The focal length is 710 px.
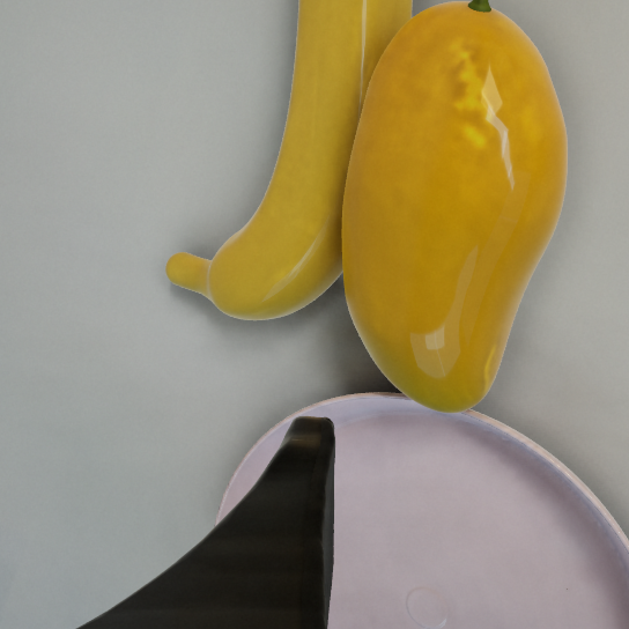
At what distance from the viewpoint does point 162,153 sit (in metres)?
0.32

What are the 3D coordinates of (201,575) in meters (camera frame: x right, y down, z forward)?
(-0.010, 0.024, 0.065)

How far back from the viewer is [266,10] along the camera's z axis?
0.28m

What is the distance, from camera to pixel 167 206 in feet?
1.04

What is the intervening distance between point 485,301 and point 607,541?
0.10 m

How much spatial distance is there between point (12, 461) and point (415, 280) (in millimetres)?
292

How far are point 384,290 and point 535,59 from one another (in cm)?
7.5

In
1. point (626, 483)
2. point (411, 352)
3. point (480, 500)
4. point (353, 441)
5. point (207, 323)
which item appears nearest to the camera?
point (411, 352)

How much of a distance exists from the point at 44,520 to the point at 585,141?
0.33 m

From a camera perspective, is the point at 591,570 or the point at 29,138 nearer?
the point at 591,570

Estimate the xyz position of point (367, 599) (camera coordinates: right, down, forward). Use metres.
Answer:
(0.022, 0.118, 0.288)

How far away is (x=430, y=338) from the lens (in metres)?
0.21

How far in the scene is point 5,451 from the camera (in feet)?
1.31

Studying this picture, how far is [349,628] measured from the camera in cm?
29.4

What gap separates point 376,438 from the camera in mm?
275

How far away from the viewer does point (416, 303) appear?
20.3 cm

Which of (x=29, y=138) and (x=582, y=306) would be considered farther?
(x=29, y=138)

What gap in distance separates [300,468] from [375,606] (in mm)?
221

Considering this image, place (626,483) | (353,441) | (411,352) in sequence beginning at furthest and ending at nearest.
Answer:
1. (353,441)
2. (626,483)
3. (411,352)

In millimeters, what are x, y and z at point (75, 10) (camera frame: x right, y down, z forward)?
(-105, -134, 329)

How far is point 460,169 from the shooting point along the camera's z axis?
18.7cm

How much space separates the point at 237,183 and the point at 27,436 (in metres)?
0.19

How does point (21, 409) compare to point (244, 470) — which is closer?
point (244, 470)
